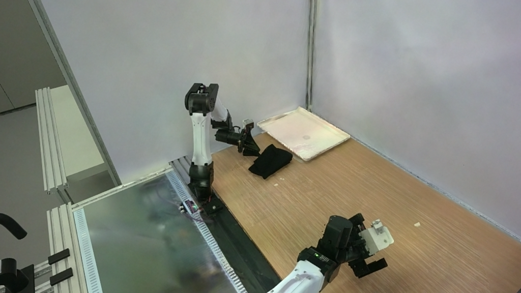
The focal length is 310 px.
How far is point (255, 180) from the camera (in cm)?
132.8
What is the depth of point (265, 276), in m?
0.975
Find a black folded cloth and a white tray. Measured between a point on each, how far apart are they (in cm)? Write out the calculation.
Black folded cloth: at (275, 156), depth ~ 137.5 cm
White tray: at (315, 139), depth ~ 153.3 cm
Offset across the image ~ 22.0 cm
Depth offset = 153.3 - 137.5 = 15.8 cm
Total distance = sqrt(offset across the image**2 + depth offset**2) = sqrt(22.0**2 + 15.8**2) = 27.1 cm
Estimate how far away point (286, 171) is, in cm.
136.3
